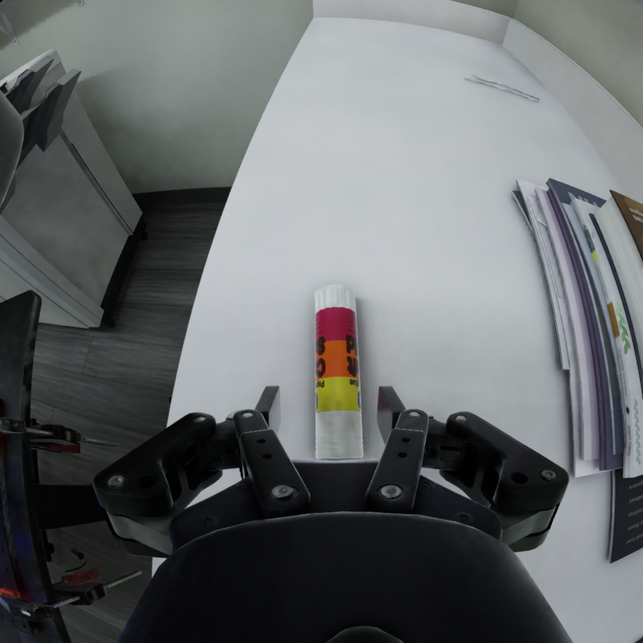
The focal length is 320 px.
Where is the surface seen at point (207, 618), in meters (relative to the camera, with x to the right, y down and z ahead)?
(-0.011, 0.030, 0.021)

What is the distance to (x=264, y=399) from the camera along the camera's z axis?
0.479 feet

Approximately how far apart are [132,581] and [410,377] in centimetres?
130.0

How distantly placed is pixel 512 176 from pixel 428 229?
0.549 feet

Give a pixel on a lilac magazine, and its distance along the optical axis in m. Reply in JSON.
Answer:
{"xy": [585, 381], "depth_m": 0.193}

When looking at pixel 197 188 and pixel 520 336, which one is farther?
pixel 197 188

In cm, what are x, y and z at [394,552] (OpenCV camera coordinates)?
(0.8, 2.6, 3.0)

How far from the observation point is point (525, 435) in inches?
7.92

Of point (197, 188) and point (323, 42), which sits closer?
point (323, 42)

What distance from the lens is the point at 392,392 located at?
0.505 ft

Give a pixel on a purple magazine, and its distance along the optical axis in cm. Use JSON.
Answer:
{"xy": [608, 461], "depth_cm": 15.8}

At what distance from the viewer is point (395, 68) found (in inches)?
17.61

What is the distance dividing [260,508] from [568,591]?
28.5 centimetres

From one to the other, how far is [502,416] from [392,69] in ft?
1.877

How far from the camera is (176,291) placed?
1.251 metres

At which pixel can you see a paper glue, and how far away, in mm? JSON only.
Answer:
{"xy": [341, 383], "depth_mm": 193}

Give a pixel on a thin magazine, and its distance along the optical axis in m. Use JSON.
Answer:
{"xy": [593, 274], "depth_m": 0.214}

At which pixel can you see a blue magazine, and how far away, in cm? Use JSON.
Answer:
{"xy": [569, 194], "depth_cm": 25.7}

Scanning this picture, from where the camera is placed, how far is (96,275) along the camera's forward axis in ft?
3.412

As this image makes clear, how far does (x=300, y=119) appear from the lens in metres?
0.362

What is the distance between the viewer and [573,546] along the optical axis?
0.517 ft

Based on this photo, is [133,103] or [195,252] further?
[195,252]
